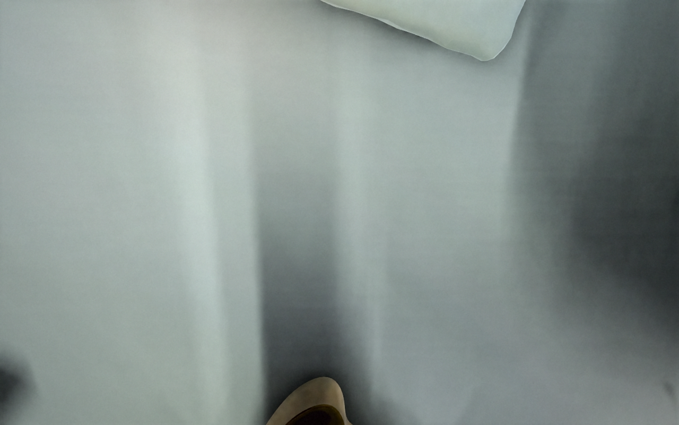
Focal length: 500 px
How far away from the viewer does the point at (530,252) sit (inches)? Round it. 5 inches
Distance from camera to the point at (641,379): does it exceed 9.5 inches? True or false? false
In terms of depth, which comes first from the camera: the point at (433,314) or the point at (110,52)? the point at (110,52)
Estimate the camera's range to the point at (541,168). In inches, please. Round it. 4 inches
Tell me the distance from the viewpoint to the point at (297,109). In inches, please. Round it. 4 inches
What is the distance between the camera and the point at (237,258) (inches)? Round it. 5 inches
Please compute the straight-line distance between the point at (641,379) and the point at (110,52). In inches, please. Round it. 6 inches
